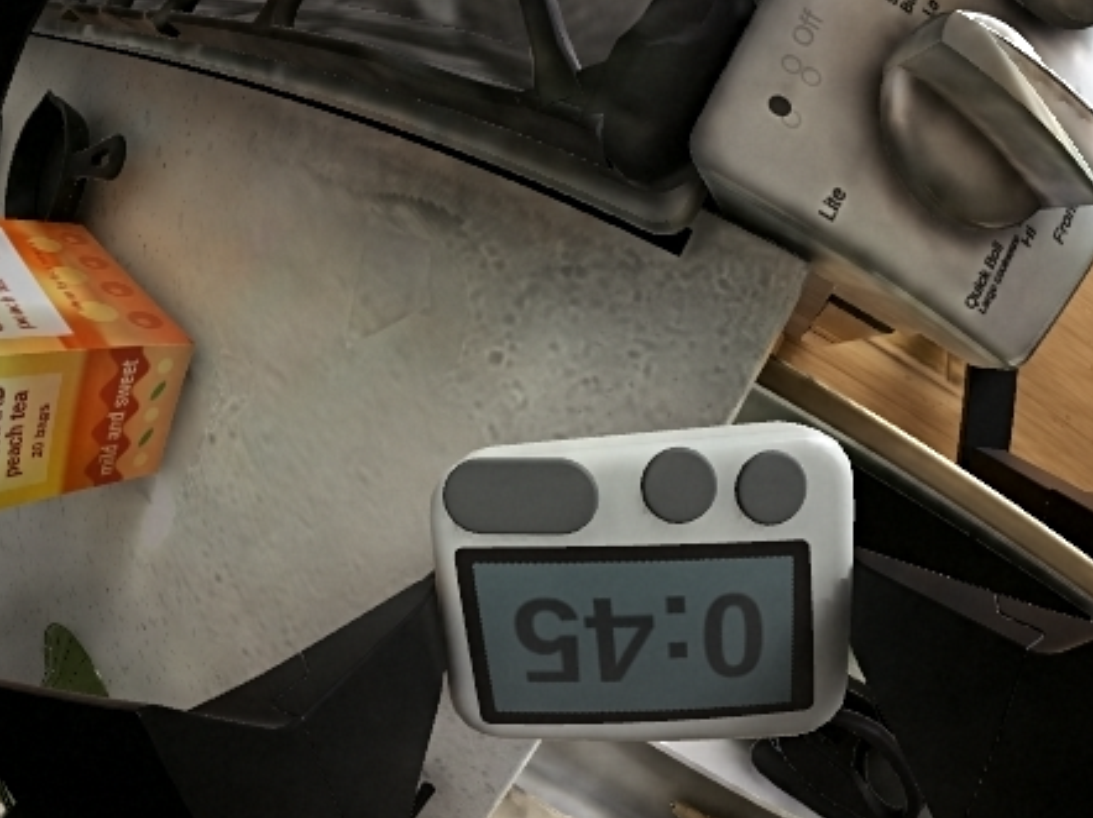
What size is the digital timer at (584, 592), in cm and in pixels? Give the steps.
Real span ~ 6.9 cm
Edges: (437, 603), (852, 573)
Span in pixels = sqrt((852 - 437)**2 + (603 - 573)**2) = 416 px
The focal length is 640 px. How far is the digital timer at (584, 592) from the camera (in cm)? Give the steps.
Depth = focal length * real span / span in pixels = 640 * 6.9 / 416 = 10.6 cm
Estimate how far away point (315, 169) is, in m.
0.20
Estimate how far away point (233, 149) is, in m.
0.21
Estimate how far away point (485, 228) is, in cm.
18.5
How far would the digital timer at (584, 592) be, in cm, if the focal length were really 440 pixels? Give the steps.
Depth = focal length * real span / span in pixels = 440 * 6.9 / 416 = 7.3 cm
